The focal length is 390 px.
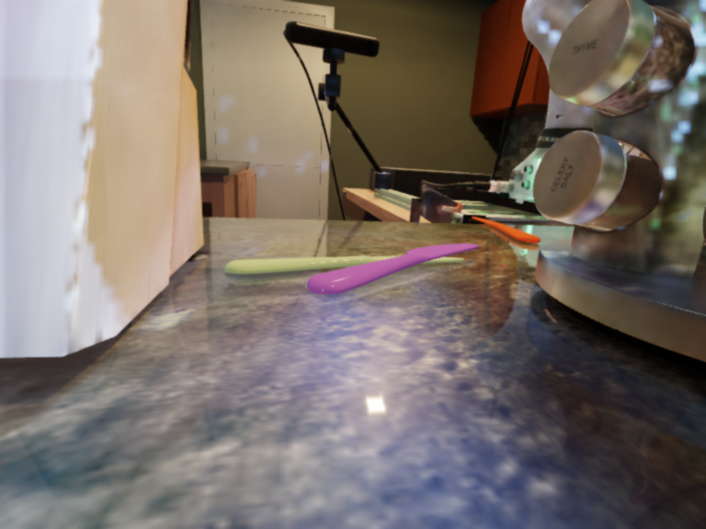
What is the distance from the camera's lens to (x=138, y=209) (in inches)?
6.39

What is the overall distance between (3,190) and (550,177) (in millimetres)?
226

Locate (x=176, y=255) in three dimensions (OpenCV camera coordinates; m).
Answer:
(-0.102, -0.005, 0.225)

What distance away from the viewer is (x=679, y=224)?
180 mm

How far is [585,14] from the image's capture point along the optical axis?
18.1 centimetres

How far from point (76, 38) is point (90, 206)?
55 mm

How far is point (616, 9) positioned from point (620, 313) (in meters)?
0.13

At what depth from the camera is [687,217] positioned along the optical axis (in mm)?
178

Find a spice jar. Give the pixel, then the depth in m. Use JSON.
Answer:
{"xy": [618, 196], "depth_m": 0.180}

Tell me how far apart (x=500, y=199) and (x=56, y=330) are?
82.8 cm

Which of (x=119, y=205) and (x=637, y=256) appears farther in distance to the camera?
(x=637, y=256)

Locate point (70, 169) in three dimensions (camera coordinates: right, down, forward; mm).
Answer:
(-87, -29, 120)

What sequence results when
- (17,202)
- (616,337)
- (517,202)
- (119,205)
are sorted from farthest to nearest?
(517,202)
(616,337)
(119,205)
(17,202)

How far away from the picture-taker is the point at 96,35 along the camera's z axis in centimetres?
12.8

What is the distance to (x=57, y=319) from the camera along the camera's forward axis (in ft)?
0.37

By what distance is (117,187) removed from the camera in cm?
14.3

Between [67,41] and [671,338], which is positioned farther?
[671,338]

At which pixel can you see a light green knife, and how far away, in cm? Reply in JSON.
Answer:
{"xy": [348, 260], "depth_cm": 26.5}

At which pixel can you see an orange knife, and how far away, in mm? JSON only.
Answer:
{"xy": [522, 237], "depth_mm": 391}

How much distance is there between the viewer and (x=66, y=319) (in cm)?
11.4

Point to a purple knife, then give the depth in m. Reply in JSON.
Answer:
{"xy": [323, 285], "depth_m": 0.210}
